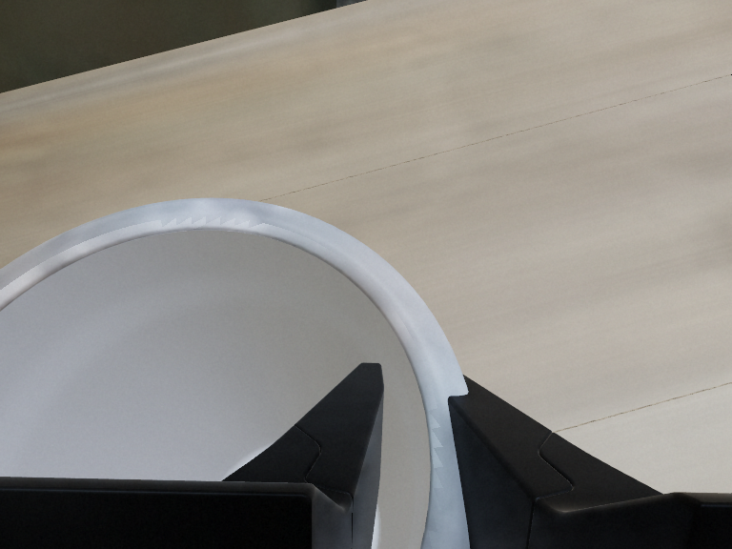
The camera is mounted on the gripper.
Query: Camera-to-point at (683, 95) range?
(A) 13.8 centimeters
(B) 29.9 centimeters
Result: B
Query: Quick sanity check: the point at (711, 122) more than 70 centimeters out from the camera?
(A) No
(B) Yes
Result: A
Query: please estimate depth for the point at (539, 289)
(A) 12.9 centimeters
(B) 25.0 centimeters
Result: B
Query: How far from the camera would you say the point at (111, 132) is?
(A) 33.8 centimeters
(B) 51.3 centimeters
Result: A
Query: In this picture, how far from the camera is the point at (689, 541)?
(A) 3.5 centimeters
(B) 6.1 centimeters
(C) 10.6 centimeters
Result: A
